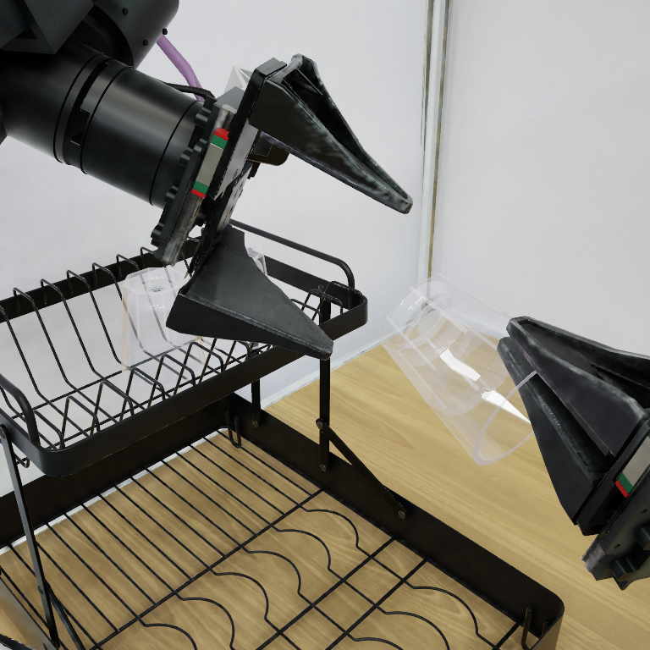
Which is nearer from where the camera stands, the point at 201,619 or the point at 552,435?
the point at 552,435

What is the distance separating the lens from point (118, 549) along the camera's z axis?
0.679 metres

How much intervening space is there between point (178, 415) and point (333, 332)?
138 mm

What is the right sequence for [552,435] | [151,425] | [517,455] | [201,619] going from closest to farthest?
[552,435] → [151,425] → [201,619] → [517,455]

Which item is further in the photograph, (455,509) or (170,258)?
(455,509)

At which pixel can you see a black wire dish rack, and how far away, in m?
(403,523), 0.645 m

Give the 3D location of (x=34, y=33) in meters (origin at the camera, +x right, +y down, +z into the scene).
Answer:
(-0.123, -0.123, 0.313)

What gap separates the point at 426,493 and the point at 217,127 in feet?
1.683

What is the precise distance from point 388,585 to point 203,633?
0.160 meters

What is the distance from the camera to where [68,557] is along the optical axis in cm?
67.1

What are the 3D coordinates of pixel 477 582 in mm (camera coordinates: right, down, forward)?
(124, 209, 602)

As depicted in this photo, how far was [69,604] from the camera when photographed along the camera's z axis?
2.052 feet

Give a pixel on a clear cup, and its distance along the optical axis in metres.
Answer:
(483, 391), 0.305 metres

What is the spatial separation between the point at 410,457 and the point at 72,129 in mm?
538

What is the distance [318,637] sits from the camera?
0.596 m

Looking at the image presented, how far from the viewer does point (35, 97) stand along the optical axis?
34.4 centimetres

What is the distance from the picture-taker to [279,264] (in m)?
0.630

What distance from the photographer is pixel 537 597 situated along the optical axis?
55.7 centimetres

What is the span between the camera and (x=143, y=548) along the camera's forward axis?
0.681 metres
